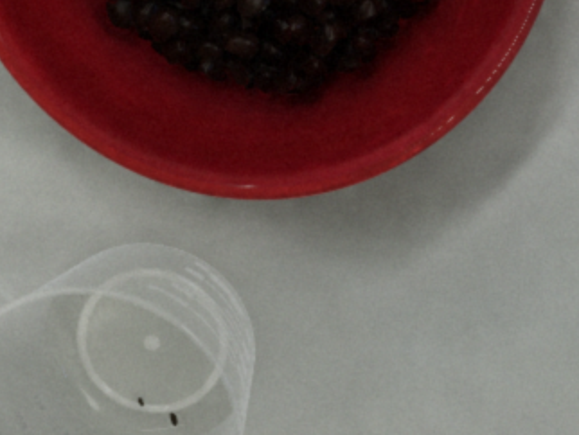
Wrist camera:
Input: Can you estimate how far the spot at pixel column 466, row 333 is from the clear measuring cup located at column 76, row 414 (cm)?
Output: 13.3
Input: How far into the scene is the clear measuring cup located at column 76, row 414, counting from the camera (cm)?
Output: 40.1
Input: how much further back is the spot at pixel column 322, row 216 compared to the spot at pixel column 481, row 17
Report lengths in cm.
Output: 5.3
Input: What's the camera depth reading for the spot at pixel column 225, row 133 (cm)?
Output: 35.3
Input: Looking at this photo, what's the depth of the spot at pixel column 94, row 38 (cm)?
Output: 35.9
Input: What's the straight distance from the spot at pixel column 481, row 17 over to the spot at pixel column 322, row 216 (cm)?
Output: 8.7
